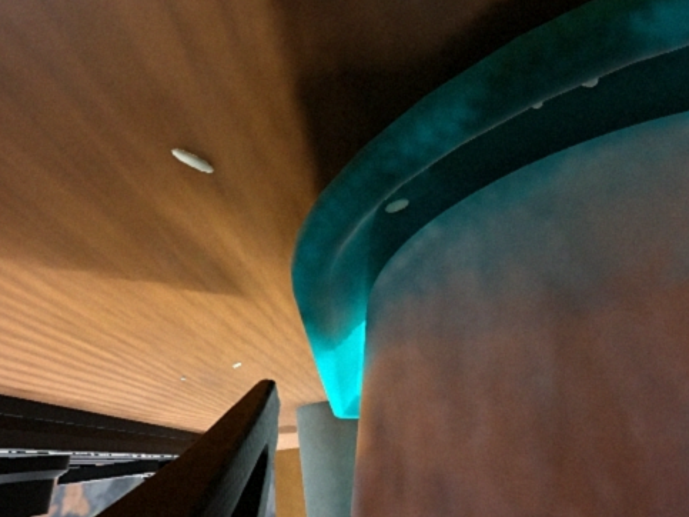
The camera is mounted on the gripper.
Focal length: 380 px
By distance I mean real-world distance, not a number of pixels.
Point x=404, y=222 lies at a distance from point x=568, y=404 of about 4.5 cm.
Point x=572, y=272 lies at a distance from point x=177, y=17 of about 5.4 cm.
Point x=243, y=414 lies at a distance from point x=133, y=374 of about 12.6 cm.
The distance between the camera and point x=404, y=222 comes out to 7.7 cm.
